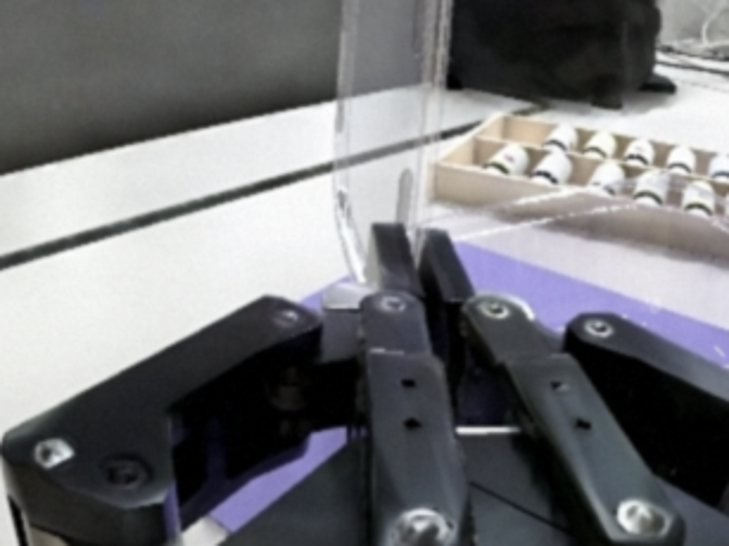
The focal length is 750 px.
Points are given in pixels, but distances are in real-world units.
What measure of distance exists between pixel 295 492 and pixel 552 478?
32 millimetres

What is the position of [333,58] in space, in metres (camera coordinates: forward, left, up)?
(0.792, 0.032, 0.233)

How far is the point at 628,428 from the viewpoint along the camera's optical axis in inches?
5.17

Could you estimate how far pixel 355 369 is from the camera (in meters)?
0.125

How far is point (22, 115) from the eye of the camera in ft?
1.835

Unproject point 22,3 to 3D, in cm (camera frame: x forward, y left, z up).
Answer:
(52.3, 27.0, 21.2)

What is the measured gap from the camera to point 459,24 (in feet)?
2.685

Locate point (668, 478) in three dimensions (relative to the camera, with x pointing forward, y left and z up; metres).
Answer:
(0.120, -0.053, -0.036)

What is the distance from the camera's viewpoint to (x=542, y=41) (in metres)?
0.813

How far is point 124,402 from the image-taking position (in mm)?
97

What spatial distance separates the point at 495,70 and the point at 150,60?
0.400 m

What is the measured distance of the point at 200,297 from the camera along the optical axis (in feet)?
1.278

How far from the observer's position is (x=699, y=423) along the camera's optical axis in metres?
0.113

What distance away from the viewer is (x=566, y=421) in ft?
0.317
